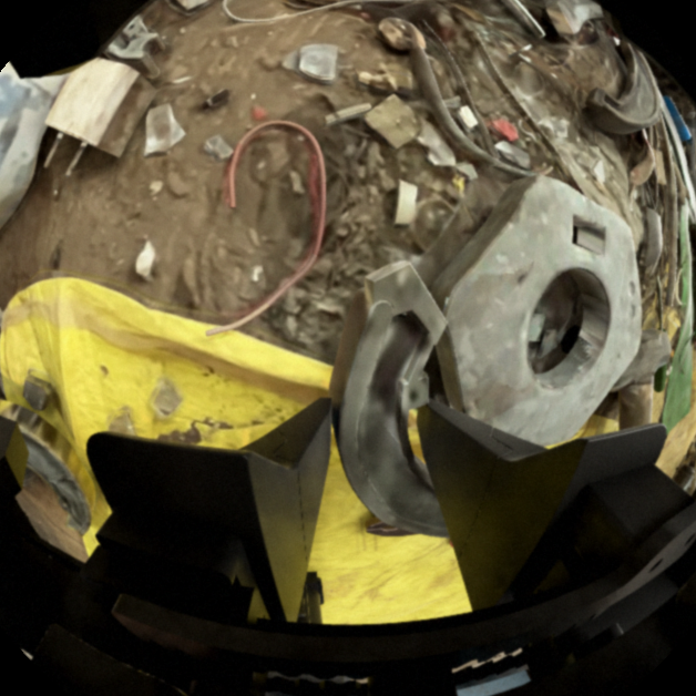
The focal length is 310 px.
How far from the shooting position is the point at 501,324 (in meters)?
0.138

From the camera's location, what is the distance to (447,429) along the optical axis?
0.079 meters

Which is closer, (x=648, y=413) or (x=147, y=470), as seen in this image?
(x=147, y=470)

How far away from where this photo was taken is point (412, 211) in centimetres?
15.6

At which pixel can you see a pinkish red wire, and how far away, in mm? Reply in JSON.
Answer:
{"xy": [280, 122], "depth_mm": 131}

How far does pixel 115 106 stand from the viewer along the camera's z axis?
88 millimetres

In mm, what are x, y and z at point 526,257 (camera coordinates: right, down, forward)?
(89, -45, 129)

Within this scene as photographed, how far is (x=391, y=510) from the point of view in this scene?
11.1cm

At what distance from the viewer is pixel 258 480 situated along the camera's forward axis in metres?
0.036

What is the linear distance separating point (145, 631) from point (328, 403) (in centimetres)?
8.0

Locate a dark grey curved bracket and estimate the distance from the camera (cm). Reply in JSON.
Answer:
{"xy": [357, 391], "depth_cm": 8.9}

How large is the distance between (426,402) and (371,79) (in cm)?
17.6

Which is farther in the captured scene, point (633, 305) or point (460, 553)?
point (633, 305)

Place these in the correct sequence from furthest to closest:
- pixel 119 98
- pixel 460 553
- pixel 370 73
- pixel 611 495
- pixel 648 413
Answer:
pixel 648 413
pixel 370 73
pixel 119 98
pixel 460 553
pixel 611 495

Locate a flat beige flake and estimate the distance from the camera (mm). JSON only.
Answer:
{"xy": [390, 122], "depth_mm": 139}

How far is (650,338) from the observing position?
0.626 feet

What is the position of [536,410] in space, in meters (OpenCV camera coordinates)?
(0.115, 0.038, 0.159)

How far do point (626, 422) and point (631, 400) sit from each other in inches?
0.90

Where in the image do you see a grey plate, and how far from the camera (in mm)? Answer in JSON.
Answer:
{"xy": [489, 357], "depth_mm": 143}

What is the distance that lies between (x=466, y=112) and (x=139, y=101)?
19.2 centimetres

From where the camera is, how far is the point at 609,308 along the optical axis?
0.472ft
